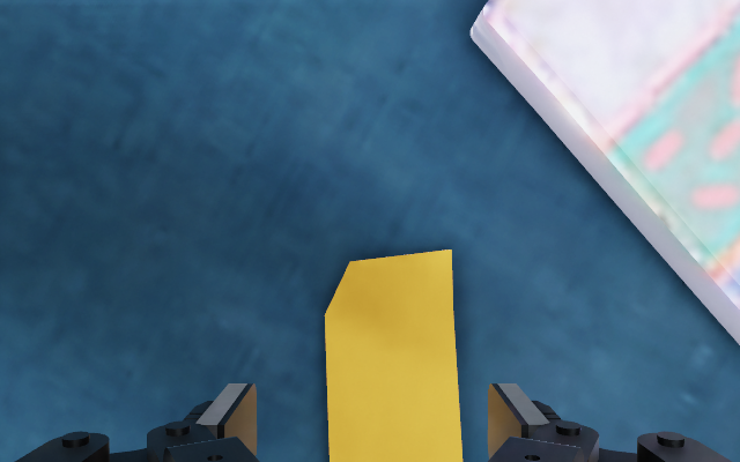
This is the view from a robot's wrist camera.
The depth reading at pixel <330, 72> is 24.5 cm.
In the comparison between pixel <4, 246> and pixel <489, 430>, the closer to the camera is pixel <489, 430>.
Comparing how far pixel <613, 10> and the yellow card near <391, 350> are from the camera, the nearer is pixel <613, 10>.
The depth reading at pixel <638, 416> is 24.9 cm.
